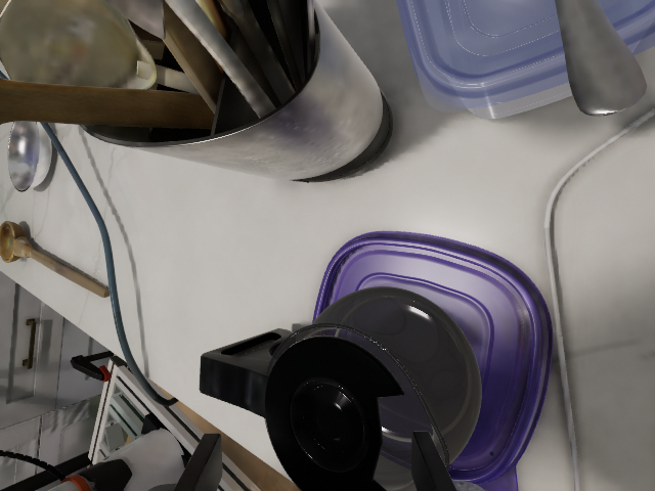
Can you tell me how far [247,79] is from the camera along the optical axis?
132mm

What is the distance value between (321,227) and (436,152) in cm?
11.1

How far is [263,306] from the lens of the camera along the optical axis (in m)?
0.332

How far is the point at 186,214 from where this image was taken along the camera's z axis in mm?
392

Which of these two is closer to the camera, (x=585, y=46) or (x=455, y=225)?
(x=585, y=46)

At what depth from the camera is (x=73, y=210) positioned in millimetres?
537

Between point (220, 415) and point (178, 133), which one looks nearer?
point (178, 133)

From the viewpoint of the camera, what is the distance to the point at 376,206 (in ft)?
0.887

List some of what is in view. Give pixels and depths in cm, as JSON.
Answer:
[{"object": "dark grey utensil", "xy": [252, 33], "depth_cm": 18.6}, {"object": "white cord", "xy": [565, 383], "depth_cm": 20.1}, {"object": "wooden spatula", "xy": [17, 96], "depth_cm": 16.1}]

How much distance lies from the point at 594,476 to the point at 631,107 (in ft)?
0.700

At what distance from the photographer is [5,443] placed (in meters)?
1.032

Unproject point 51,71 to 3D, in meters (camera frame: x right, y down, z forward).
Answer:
(-0.168, -0.106, 0.207)

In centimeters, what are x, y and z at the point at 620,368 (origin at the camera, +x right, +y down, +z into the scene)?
(16.7, 7.0, 19.3)

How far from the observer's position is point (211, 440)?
0.475 feet

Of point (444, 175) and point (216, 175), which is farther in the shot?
point (216, 175)

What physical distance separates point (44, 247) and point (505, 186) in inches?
28.16

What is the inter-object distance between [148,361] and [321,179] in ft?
1.109

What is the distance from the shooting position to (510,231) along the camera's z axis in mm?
222
